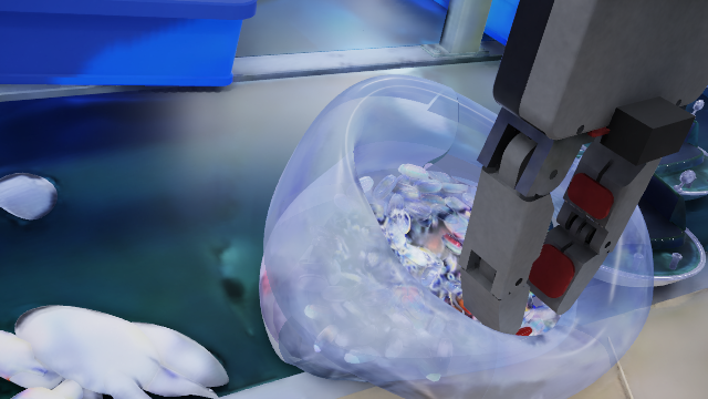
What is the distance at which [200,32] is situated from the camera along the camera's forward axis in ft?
2.451

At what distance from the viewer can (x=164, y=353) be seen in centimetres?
46.7

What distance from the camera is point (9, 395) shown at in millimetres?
438

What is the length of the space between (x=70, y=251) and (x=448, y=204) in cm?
28.2

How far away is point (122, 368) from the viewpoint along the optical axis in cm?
44.5

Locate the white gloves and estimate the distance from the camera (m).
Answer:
(147, 357), 0.458 m

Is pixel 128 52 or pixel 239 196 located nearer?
pixel 239 196

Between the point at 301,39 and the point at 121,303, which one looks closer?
the point at 121,303

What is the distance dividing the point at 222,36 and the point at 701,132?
1.906ft

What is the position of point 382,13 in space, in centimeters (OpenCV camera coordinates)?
(3.9, -25.9, 106.7)

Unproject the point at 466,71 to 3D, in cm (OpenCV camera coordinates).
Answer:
(14.1, -16.1, 95.9)

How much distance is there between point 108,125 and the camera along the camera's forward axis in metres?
0.705

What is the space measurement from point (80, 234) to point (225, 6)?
0.274 metres

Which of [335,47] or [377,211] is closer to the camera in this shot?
[377,211]

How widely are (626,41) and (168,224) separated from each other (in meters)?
0.373

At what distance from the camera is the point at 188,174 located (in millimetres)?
660

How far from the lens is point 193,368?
46.5cm

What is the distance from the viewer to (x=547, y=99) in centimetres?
36.2
